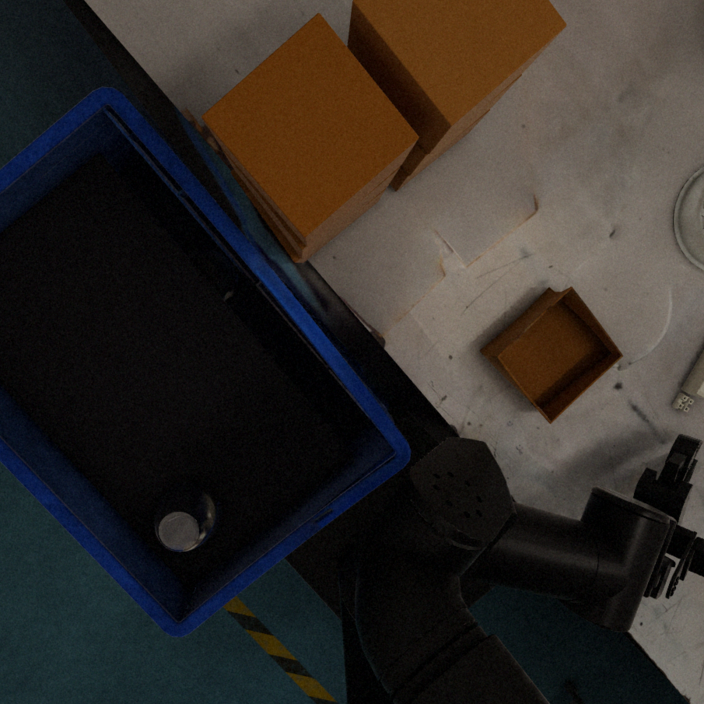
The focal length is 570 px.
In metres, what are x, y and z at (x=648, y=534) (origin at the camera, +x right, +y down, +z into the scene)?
(0.281, 0.173, 0.534)

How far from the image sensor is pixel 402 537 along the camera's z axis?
1.312 ft

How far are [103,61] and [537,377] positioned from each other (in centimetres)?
145.3

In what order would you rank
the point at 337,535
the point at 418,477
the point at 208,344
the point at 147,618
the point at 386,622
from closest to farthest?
1. the point at 386,622
2. the point at 418,477
3. the point at 208,344
4. the point at 337,535
5. the point at 147,618

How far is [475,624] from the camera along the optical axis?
1.241 ft

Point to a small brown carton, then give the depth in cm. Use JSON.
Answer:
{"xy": [574, 344], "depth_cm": 80.5}

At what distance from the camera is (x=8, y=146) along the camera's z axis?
5.106ft

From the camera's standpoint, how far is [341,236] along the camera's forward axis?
2.541 feet

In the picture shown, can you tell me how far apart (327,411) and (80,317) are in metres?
0.35

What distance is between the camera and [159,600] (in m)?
0.69

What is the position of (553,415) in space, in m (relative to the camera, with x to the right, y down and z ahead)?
(0.271, 0.086, 0.760)

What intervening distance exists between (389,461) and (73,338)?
16.54 inches

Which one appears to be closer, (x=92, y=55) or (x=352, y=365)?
(x=352, y=365)

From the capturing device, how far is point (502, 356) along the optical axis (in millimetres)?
801

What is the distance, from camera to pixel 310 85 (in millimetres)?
464

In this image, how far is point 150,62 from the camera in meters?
0.74

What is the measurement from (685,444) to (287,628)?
1.39m

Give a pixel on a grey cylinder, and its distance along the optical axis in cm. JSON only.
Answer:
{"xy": [184, 525], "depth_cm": 68.7}

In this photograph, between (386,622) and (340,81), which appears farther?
(340,81)
